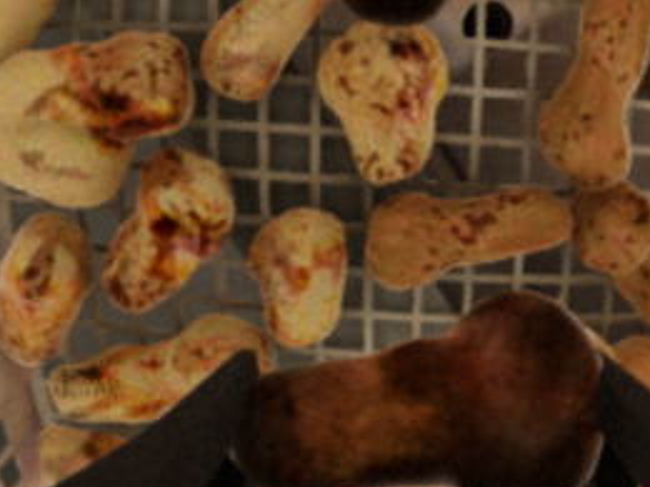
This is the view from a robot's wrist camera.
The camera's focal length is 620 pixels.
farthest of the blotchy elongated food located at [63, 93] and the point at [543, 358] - The blotchy elongated food located at [63, 93]
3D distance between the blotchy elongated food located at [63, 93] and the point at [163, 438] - 12 cm
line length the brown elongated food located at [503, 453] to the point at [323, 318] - 12 cm
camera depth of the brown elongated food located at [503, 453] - 8 cm
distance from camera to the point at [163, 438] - 8 cm
